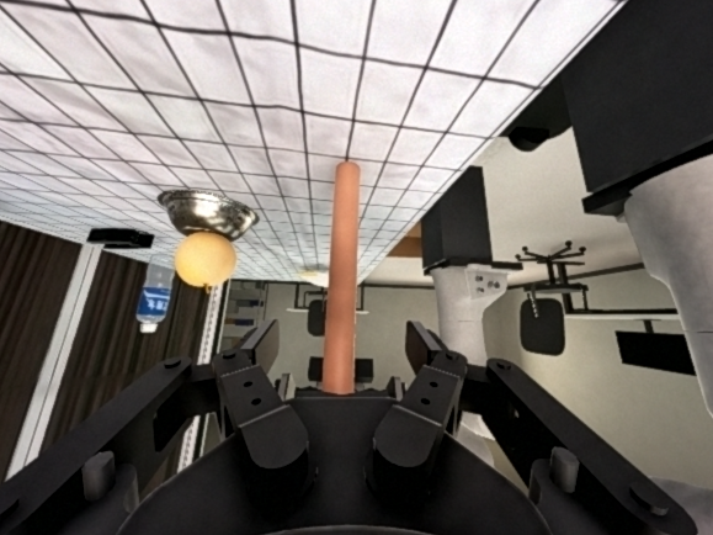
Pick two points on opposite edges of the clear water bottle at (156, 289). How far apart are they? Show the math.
Real size ≈ 18.3 cm
Edges: (148, 323), (165, 254)
Size in the image = √((165 - 148)² + (323 - 254)²) = 71 px
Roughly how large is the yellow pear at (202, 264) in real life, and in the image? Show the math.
Real size ≈ 7.4 cm
Edges: (193, 284), (218, 234)
Size in the image = √((218 - 193)² + (284 - 234)²) = 56 px
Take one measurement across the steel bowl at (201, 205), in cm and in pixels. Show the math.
Real size ≈ 5.3 cm
Edges: (205, 231), (209, 192)
Size in the image = √((209 - 205)² + (231 - 192)²) = 39 px
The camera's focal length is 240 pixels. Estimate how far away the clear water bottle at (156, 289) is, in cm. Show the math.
Distance from the camera = focal length · real size / size in the image = 240 · 18.3 / 71 = 61.9 cm
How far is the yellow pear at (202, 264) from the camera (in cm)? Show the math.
Distance from the camera = focal length · real size / size in the image = 240 · 7.4 / 56 = 31.7 cm
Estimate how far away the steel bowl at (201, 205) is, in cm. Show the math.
Distance from the camera = focal length · real size / size in the image = 240 · 5.3 / 39 = 32.6 cm
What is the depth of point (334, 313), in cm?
20.5
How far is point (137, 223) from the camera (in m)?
0.439
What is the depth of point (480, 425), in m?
0.509
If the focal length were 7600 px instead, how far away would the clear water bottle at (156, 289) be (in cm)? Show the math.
Distance from the camera = focal length · real size / size in the image = 7600 · 18.3 / 71 = 1958.9 cm
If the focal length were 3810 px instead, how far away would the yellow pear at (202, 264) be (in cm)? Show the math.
Distance from the camera = focal length · real size / size in the image = 3810 · 7.4 / 56 = 503.5 cm
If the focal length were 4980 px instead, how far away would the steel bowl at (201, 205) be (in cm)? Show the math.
Distance from the camera = focal length · real size / size in the image = 4980 · 5.3 / 39 = 676.8 cm
